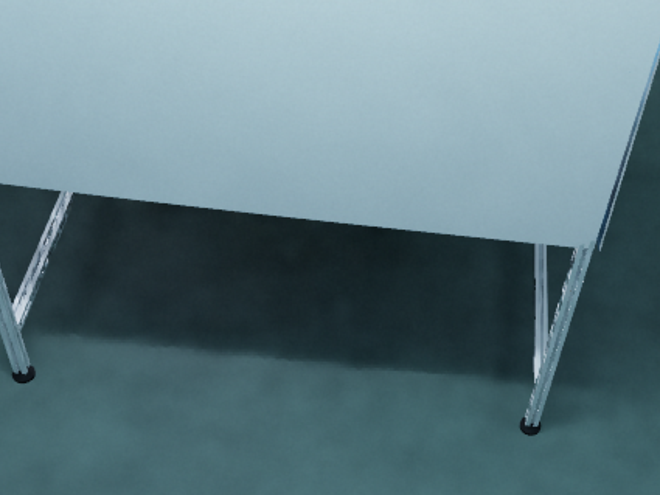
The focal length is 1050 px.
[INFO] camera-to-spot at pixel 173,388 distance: 2.57 metres
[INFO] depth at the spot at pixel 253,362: 2.62 metres
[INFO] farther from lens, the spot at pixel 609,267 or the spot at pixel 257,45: The spot at pixel 609,267
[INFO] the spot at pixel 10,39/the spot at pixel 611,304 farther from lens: The spot at pixel 611,304
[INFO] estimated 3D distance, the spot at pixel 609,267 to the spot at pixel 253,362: 1.02 metres
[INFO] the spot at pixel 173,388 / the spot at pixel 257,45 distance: 1.08 metres
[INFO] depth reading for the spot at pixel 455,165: 1.89 metres
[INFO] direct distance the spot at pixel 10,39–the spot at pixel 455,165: 0.78 metres
